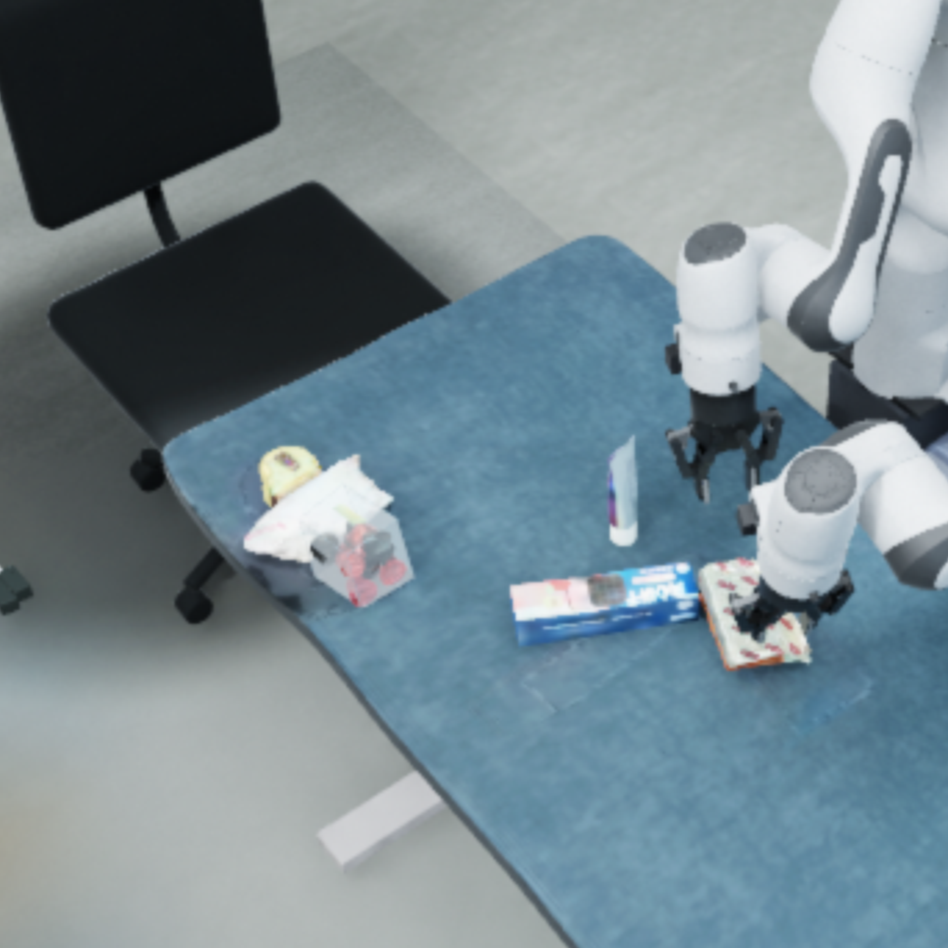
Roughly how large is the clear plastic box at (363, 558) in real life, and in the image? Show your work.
Actual size ~ 14.1 cm
Edge pixels: (318, 502), (390, 591)
Size in pixels = sqrt((390 - 318)**2 + (591 - 502)**2) = 114 px
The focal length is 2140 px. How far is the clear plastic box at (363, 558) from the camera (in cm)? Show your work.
Distance from the camera = focal length * actual size / size in pixels = 2140 * 14.1 / 114 = 264.7 cm
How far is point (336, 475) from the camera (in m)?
2.650
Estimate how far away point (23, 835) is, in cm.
319.3
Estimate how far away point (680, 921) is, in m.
2.243
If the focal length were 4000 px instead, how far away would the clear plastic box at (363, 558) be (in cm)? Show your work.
Distance from the camera = focal length * actual size / size in pixels = 4000 * 14.1 / 114 = 494.7 cm
